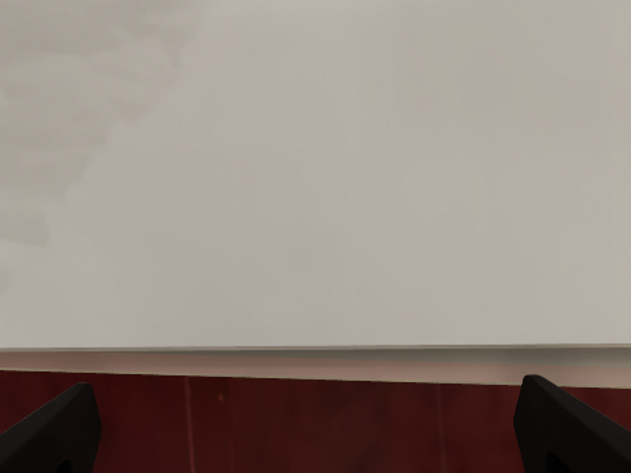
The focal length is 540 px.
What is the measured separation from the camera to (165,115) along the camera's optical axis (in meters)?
0.113

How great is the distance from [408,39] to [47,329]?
0.097 m

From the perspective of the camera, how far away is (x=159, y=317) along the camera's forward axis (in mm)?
111

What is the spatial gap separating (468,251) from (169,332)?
0.211ft

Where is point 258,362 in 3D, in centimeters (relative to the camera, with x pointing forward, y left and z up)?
(12.1, 1.3, -2.8)

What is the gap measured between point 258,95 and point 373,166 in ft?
0.093

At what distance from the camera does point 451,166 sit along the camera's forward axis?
11.4 centimetres

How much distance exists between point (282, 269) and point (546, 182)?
58 millimetres

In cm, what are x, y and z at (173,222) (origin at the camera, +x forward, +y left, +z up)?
(11.2, 3.0, 0.3)

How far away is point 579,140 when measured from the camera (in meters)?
0.114

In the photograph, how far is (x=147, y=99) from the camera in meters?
0.113

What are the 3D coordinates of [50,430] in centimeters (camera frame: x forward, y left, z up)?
(9.2, 4.6, -3.3)

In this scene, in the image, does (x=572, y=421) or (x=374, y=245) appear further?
(x=374, y=245)

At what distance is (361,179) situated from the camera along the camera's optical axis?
0.372 feet

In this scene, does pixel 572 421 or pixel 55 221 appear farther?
pixel 55 221

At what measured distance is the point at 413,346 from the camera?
113 mm

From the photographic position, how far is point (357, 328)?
112 millimetres

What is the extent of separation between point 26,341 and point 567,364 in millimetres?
117

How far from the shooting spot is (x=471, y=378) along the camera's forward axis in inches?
4.79

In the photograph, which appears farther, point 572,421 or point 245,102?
point 245,102

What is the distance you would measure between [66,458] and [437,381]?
3.04 inches
